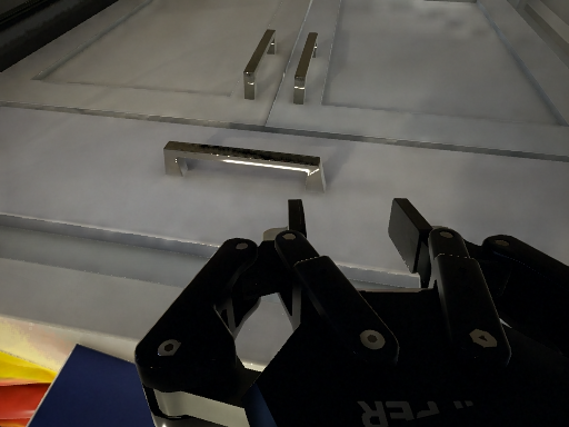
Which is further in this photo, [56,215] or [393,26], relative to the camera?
[393,26]

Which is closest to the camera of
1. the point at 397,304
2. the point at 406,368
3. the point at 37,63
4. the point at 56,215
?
the point at 406,368

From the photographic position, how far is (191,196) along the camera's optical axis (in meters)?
0.284

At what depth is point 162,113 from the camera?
0.373 m

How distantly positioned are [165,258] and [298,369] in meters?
0.216

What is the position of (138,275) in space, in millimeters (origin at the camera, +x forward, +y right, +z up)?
(254, -116, -49)

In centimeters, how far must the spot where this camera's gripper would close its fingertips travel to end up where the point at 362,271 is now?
8.2

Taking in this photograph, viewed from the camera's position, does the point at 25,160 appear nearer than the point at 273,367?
No

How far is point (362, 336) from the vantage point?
74mm

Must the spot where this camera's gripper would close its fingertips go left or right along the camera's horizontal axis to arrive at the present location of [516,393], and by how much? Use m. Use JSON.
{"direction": "right", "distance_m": 0.017}

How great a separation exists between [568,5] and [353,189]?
572 mm

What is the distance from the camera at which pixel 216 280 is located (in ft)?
0.329

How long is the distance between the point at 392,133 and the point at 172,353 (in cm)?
32.7

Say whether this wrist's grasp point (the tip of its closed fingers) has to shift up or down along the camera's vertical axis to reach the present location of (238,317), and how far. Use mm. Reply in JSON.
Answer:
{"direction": "down", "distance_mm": 38}

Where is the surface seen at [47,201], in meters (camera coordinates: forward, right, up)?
(0.280, -0.207, 0.010)

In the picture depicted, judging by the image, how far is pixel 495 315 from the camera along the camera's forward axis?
0.081 m

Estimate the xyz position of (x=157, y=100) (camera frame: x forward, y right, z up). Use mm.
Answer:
(393, -156, 138)

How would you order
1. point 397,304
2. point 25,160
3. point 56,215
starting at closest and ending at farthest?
point 397,304 → point 56,215 → point 25,160

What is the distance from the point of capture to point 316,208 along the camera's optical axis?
273mm

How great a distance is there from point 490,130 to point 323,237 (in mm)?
242

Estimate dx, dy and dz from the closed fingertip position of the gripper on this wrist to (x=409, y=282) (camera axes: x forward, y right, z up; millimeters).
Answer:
(65, 60, -52)

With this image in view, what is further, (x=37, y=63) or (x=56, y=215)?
(x=37, y=63)

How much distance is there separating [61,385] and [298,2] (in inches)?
27.90

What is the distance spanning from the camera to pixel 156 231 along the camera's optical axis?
25.7cm

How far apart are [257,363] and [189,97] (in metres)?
0.332

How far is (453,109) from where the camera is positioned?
0.391 meters

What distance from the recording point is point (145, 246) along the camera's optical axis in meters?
0.267
